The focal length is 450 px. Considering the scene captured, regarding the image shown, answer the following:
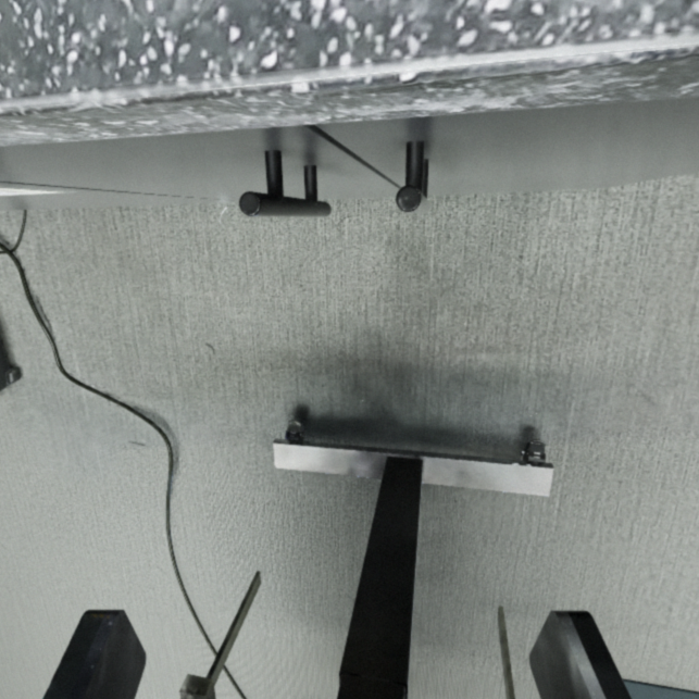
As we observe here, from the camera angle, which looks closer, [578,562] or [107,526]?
[578,562]

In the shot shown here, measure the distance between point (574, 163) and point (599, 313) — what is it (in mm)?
617

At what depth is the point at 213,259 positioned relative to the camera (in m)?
1.020

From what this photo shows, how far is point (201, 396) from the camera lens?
44.35 inches

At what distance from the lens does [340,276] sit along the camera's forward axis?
3.199ft

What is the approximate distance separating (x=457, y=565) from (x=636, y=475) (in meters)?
0.466

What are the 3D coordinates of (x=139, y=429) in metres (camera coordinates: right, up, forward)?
(-0.573, -0.222, 1.194)

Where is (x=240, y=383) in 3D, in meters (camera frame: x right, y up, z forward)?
(-0.269, -0.086, 1.094)

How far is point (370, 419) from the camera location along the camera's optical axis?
1.053 meters

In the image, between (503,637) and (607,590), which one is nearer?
(503,637)

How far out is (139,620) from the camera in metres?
1.410

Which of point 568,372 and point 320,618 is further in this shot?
point 320,618

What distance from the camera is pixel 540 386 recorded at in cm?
95.7

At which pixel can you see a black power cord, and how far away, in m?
(149, 422), 1.153 m

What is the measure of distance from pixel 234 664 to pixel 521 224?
4.987 ft

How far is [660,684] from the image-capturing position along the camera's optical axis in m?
1.098

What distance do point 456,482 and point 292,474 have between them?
42.0 centimetres

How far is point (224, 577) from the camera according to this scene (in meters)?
1.284
